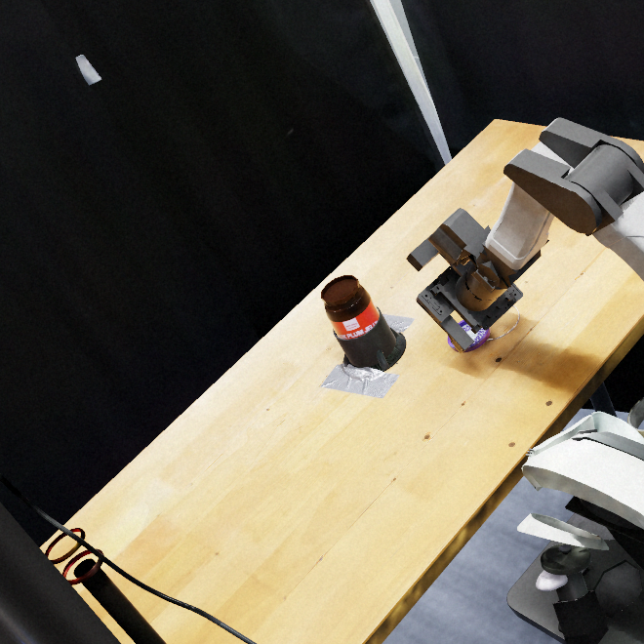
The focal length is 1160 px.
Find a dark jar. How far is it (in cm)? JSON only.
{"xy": [355, 314], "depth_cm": 169.9}
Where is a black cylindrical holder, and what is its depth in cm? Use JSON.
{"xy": [374, 349], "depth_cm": 173.2}
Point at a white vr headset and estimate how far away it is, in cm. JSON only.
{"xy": [636, 495], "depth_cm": 111.6}
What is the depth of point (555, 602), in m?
1.270
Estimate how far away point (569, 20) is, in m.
2.003
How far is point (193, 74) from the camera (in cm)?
205.5
